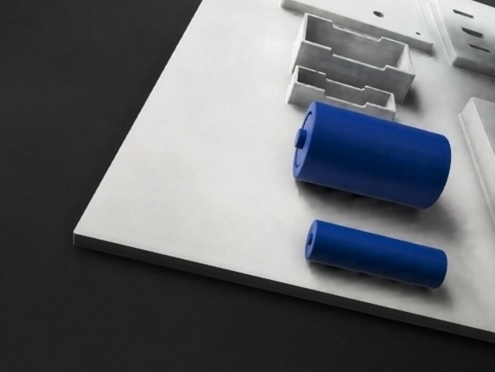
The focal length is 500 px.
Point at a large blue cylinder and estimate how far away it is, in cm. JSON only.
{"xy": [367, 159], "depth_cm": 19.3}
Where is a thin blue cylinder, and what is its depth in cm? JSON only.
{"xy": [330, 249], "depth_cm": 17.2}
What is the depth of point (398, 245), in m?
0.178
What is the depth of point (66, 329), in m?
0.144
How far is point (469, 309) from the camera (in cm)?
18.5
